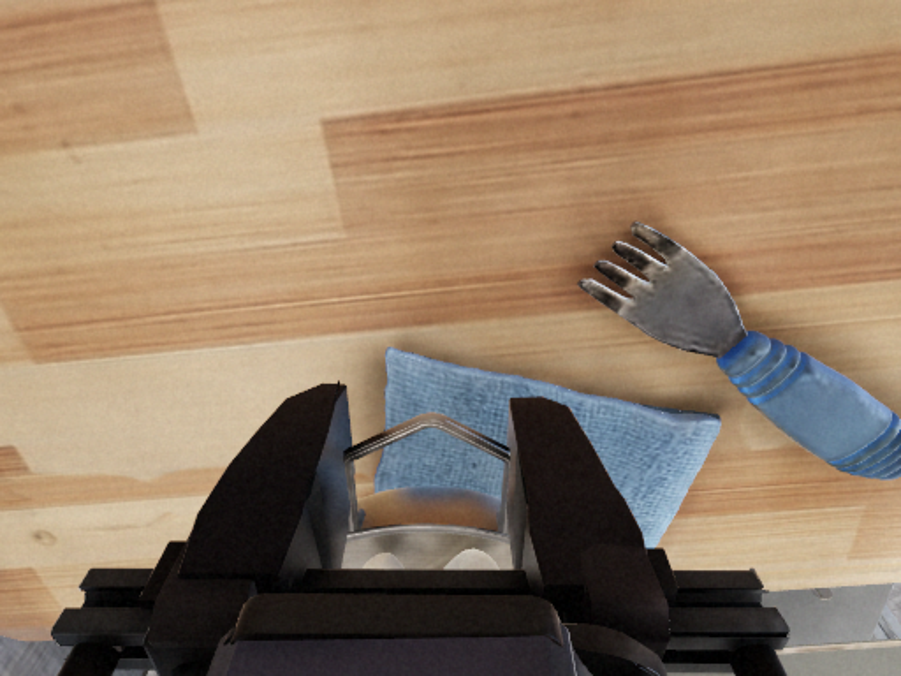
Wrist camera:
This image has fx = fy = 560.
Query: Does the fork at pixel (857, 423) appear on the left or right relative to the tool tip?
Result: right
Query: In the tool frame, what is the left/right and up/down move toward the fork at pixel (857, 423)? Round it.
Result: 13 centimeters right, then 3 centimeters down
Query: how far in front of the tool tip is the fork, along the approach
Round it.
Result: 4 centimeters
